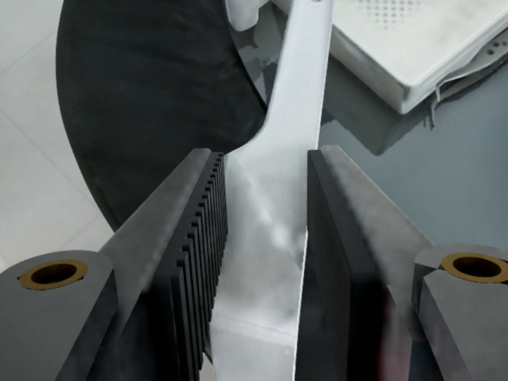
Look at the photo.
Measured along the approach axis, the fingertips are short of the grey perforated strip by 128 millimetres.
Relative to the end effector, the grey perforated strip falls on the right.
In the wrist view, the vertical jog that puts the tool tip in line with the grey perforated strip is 26 millimetres up.
